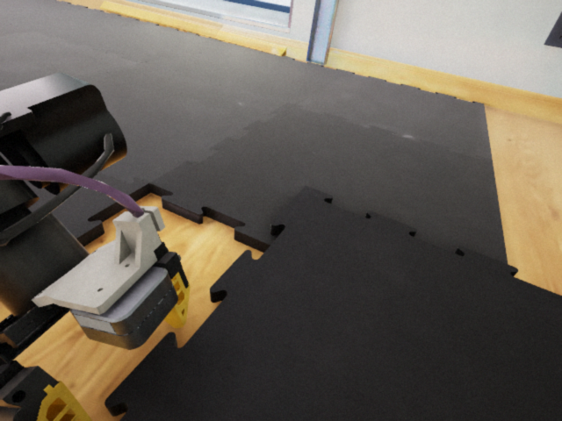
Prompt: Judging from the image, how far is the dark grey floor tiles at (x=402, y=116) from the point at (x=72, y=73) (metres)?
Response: ~0.85 m

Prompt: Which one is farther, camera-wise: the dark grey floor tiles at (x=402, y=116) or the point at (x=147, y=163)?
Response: the dark grey floor tiles at (x=402, y=116)

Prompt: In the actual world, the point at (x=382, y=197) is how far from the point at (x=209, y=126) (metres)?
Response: ~0.37 m

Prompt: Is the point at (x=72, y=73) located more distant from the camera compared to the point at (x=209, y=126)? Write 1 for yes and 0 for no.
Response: 1

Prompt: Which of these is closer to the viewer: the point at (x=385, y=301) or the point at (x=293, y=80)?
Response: the point at (x=385, y=301)

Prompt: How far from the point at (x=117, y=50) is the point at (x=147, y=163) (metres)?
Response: ~0.75 m

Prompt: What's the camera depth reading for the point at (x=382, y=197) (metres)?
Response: ~0.52 m

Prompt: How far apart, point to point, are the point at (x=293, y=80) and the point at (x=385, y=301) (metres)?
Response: ~0.85 m

